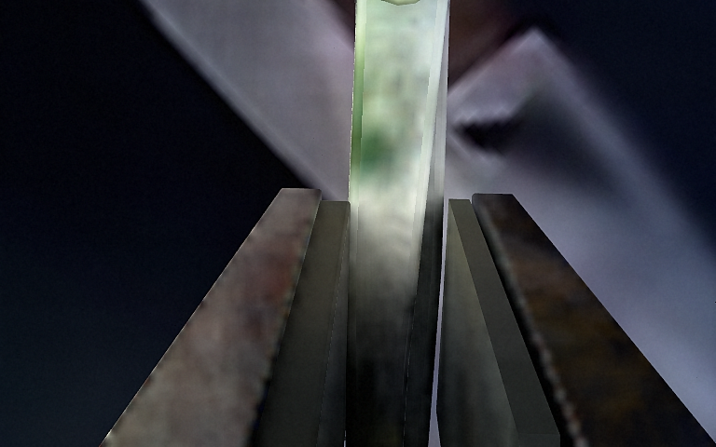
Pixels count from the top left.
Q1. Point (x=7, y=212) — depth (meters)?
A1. 0.173

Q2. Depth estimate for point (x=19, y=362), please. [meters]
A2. 0.171

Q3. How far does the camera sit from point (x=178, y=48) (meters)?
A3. 0.174

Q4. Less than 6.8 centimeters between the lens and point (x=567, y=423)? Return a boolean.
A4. True

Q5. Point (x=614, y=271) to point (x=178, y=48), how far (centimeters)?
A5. 11.6

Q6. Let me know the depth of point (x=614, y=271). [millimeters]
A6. 168

